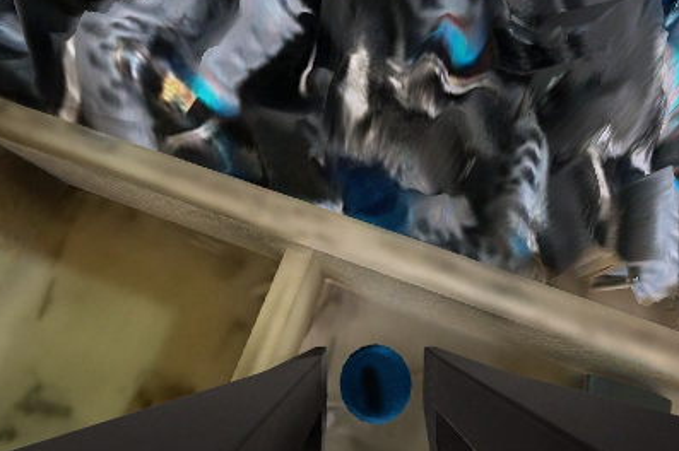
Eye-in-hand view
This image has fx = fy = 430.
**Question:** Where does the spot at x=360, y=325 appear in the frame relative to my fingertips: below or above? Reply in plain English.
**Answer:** In the frame, the spot at x=360, y=325 is above the fingertips.

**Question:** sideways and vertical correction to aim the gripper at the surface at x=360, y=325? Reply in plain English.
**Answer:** Lining up the fingers on the surface at x=360, y=325 means moving them 0.003m to the left and 0.008m up.

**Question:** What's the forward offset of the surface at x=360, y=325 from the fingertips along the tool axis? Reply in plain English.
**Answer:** Along the tool axis, the surface at x=360, y=325 sits beyond the tool tip by 0.007m.

